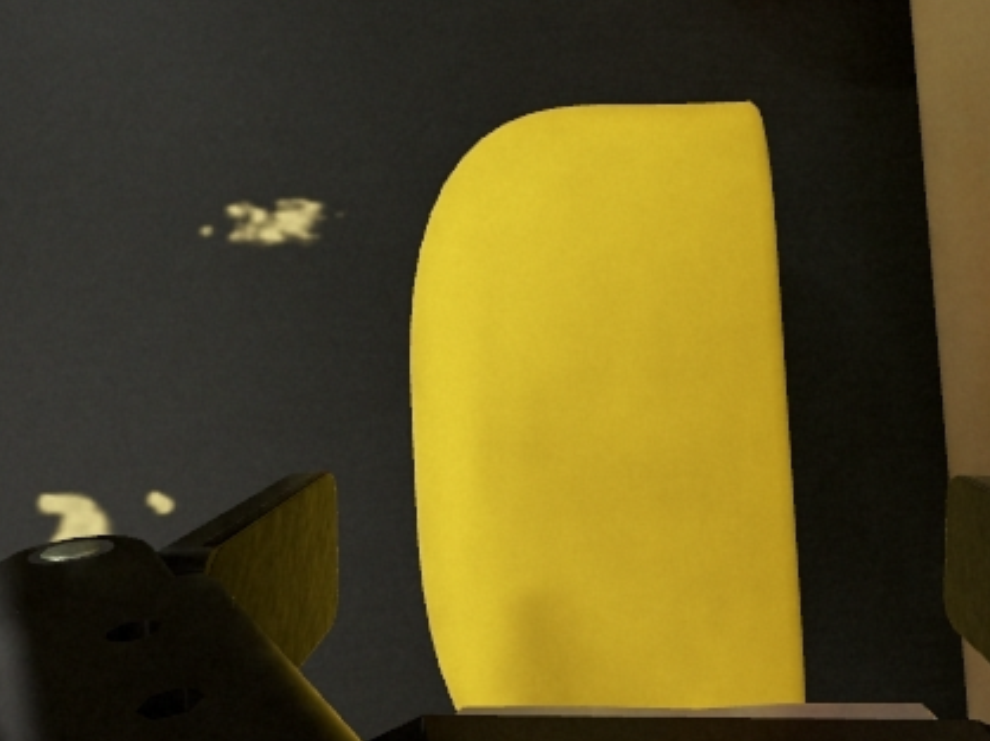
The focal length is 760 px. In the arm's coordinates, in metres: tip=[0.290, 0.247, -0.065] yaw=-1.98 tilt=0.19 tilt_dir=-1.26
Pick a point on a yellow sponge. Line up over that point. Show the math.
Yellow sponge: at (602, 519)
Spot straight below the gripper: (610, 494)
Offset right in the image ≈ -0.001 m
Offset up in the image ≈ -0.005 m
Image right, in the arm's axes = (cos(yaw), sin(yaw)) = (cos(-1.98), sin(-1.98)) = (-0.398, -0.917)
Image up, in the arm's axes = (-sin(yaw), cos(yaw)) = (0.917, -0.398)
Move = offset right · image right + offset up · image up = -0.001 · (-0.398, -0.917) + (-0.005) · (0.917, -0.398) = (-0.004, 0.003) m
New position = tip + move = (0.290, 0.247) + (-0.004, 0.003) = (0.286, 0.250) m
Length of the move = √((-0.004)² + 0.003²) = 0.005 m
Lined up to begin with (within 0.02 m)? 0.005 < 0.02, so yes
